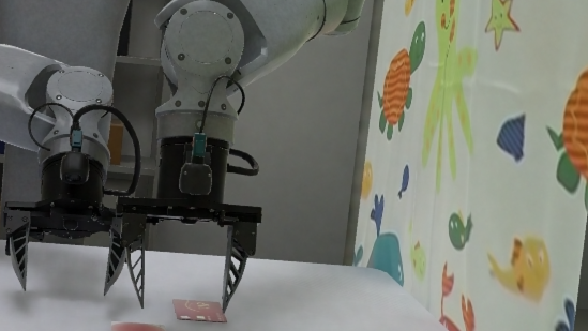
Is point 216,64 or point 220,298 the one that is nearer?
point 216,64

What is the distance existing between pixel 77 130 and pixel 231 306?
0.870 ft

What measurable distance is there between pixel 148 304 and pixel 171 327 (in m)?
0.089

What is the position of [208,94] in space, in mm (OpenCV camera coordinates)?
(-79, -65, 982)

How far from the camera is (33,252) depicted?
136.8 cm

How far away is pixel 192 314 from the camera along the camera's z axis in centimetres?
113.7

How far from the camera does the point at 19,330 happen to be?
1.011 meters

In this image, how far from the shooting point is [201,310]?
116.0 centimetres

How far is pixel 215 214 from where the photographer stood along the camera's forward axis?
3.361ft

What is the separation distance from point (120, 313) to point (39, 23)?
0.492m

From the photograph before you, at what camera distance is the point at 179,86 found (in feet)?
3.332

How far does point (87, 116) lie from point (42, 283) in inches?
7.87

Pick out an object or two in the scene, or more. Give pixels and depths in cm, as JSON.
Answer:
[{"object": "red card", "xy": [214, 311], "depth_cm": 116.2}]

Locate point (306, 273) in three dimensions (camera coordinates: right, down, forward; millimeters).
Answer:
(17, 146, 1429)

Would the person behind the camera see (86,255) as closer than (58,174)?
No

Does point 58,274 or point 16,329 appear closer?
point 16,329

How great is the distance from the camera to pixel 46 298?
114.3 centimetres

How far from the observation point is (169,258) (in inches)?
56.09
